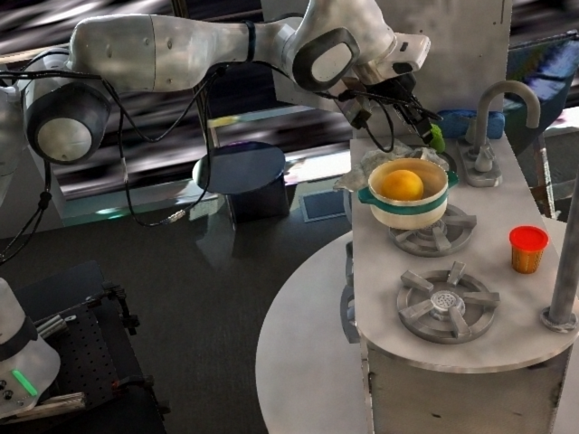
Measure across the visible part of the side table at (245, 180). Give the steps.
Real size: about 40.1 cm
Edge pixels: (243, 142), (249, 221)
Apparent size = sqrt((249 - 243)^2 + (221 - 142)^2) = 79 px
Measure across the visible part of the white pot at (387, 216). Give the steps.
Real size: about 13.0 cm
Edge pixels: (370, 175), (445, 210)
Apparent size = sqrt((445 - 370)^2 + (210 - 175)^2) = 83 px
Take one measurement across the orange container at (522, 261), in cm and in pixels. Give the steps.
Real size: about 3.8 cm
Edge pixels: (511, 258), (539, 260)
Apparent size = sqrt((539 - 511)^2 + (260 - 258)^2) = 28 px
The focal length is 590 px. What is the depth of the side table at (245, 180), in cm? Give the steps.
Distance = focal length * real size / apparent size = 590 * 40.1 / 79 = 299.5 cm
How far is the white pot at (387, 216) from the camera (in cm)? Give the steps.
Distance = focal length * real size / apparent size = 590 * 13.0 / 83 = 92.4 cm
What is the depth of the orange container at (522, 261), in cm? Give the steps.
Distance = focal length * real size / apparent size = 590 * 3.8 / 28 = 80.1 cm
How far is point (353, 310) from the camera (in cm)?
90.1
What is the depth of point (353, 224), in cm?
99.4
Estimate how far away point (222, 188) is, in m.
2.70
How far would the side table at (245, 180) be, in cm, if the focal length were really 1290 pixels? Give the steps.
Distance = focal length * real size / apparent size = 1290 * 40.1 / 79 = 654.8 cm
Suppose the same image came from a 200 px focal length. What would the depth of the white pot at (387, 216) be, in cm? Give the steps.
Distance = focal length * real size / apparent size = 200 * 13.0 / 83 = 31.3 cm
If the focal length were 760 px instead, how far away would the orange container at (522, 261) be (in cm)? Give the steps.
Distance = focal length * real size / apparent size = 760 * 3.8 / 28 = 103.1 cm
